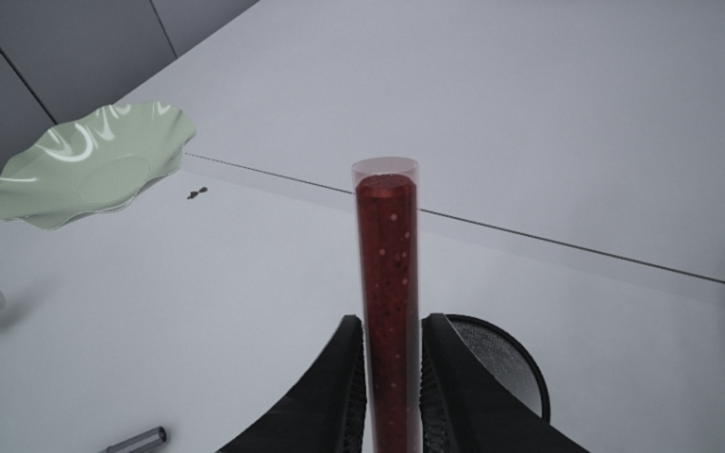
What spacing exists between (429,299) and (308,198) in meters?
0.18

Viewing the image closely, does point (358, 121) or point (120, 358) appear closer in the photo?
point (120, 358)

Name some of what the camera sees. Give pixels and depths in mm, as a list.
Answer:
- red glitter glue tube [387,334]: 98 mm
- pale green wavy plate [98,147]: 568 mm

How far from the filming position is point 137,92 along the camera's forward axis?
2.291 ft

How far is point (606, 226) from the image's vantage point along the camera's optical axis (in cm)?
39.2

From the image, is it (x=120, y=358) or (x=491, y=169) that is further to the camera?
(x=491, y=169)

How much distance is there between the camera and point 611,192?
42.0cm

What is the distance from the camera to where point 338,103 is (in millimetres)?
596

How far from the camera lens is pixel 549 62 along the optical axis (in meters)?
0.60

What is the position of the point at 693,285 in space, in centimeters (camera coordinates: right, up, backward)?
(26.3, -4.7, -34.2)

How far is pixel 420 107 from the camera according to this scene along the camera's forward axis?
0.56m

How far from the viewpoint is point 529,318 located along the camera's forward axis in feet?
1.12

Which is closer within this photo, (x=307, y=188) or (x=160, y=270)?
(x=160, y=270)

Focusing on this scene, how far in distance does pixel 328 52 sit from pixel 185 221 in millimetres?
393

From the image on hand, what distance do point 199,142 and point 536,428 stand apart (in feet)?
1.91

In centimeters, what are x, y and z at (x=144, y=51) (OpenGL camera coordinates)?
(-36.7, 29.6, -72.6)

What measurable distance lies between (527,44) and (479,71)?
0.10m

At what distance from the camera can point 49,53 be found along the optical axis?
600 millimetres
